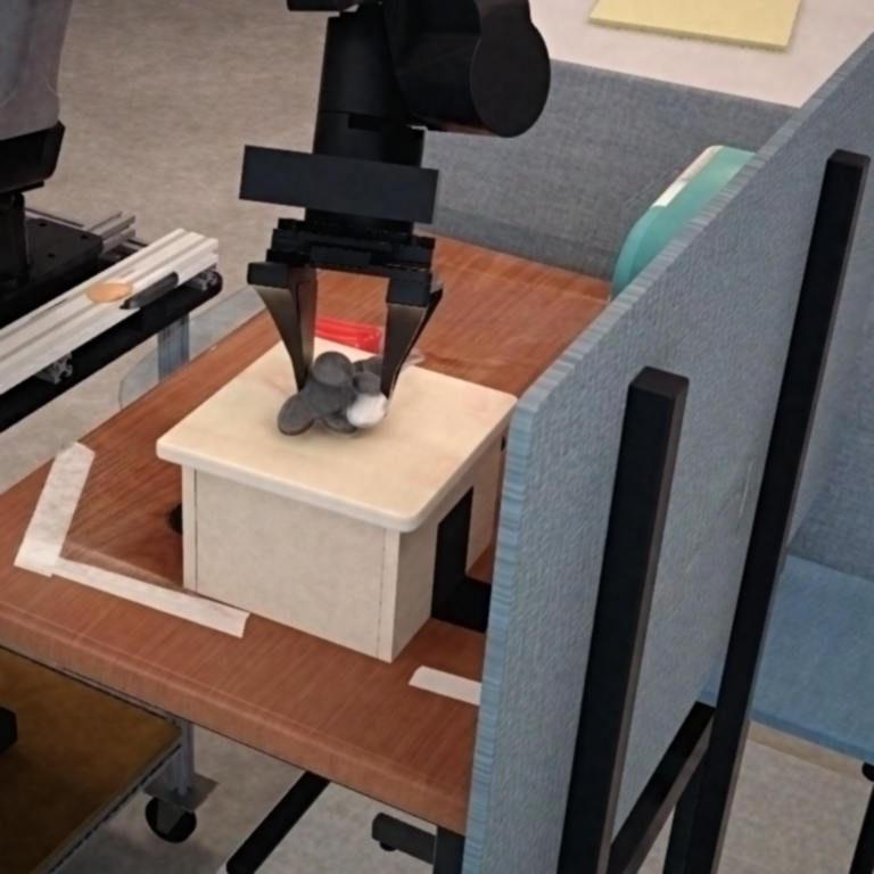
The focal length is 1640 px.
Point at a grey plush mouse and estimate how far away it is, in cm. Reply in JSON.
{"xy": [347, 409], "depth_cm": 89.1}
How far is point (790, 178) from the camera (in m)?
0.861
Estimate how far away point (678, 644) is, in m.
0.959
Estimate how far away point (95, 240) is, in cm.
126.1
